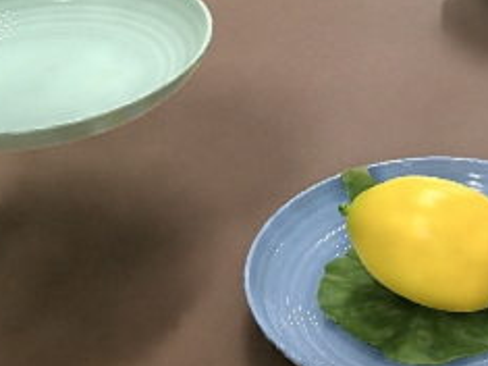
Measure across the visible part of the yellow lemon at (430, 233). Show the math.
Physical size ≈ 6.3 cm
Edge pixels: (400, 295), (456, 183)
Size in the image = √((456 - 400)² + (295 - 183)²) = 125 px
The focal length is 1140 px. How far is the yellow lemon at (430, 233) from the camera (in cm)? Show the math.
Depth = focal length × physical size / size in the image = 1140 × 6.3 / 125 = 57.5 cm
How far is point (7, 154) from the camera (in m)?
0.757
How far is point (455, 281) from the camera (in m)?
0.553
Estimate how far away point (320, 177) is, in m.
0.711
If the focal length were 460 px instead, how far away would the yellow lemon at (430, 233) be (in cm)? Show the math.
Depth = focal length × physical size / size in the image = 460 × 6.3 / 125 = 23.2 cm
